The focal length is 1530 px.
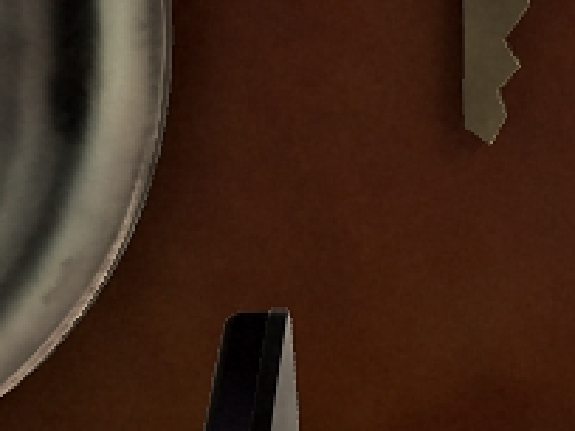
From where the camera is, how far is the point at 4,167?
0.216 metres

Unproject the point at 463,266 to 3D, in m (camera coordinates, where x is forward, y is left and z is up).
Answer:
(0.231, -0.027, -0.008)

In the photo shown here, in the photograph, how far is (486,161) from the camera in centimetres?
21.9

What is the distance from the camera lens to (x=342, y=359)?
0.244 metres

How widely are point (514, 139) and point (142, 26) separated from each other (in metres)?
0.056

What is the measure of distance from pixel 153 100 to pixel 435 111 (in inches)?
1.56

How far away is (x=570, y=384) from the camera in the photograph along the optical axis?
243 mm

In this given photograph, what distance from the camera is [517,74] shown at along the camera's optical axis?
21.0cm

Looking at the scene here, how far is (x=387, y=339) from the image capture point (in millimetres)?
241

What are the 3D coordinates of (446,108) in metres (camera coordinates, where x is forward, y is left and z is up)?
(0.215, -0.022, 0.015)

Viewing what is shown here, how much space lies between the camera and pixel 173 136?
0.727 ft

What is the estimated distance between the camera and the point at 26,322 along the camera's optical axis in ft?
0.753

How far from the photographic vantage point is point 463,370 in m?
0.243

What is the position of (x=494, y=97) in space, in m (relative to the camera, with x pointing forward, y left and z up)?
(0.209, -0.028, 0.016)
